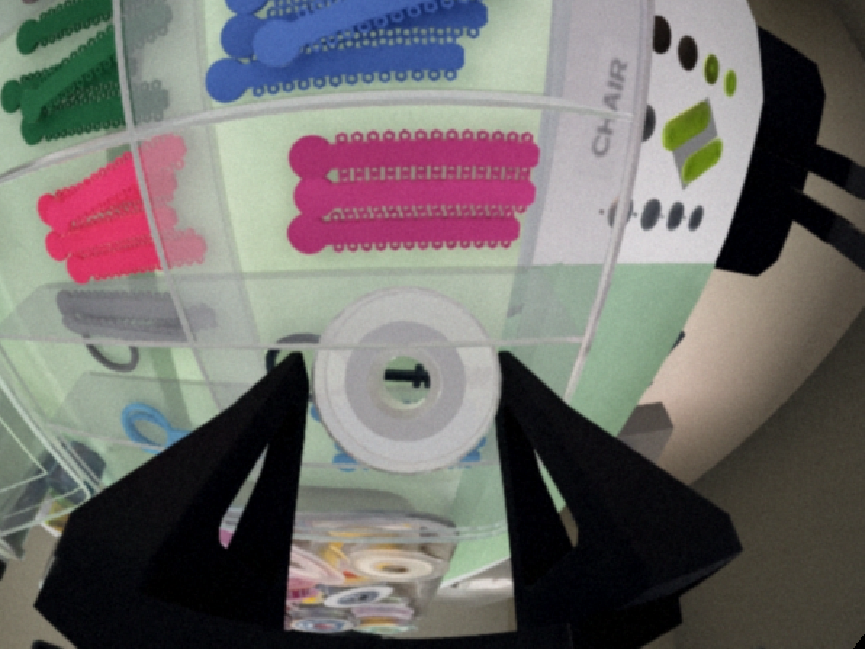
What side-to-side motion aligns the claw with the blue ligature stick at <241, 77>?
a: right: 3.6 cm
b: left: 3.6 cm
b

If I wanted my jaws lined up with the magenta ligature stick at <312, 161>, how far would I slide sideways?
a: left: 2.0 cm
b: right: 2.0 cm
a

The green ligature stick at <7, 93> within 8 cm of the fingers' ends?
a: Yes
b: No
b

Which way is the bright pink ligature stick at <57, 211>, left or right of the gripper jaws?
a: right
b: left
b

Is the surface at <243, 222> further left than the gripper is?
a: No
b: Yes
b

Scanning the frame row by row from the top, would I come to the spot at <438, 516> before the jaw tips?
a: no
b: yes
a

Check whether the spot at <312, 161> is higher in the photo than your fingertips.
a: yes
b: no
a

